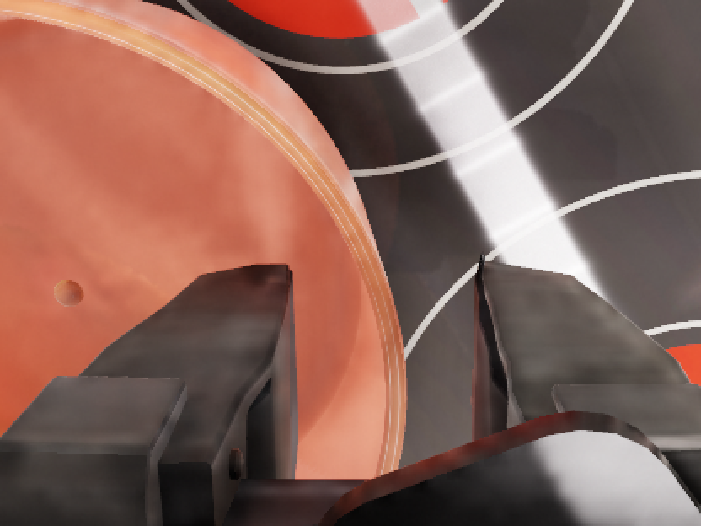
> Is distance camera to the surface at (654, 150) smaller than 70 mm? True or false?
False.
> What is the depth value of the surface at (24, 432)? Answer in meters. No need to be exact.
~0.07 m.
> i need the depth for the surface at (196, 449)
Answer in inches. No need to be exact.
~3 in.
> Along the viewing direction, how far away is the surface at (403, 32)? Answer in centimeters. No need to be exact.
~13 cm.
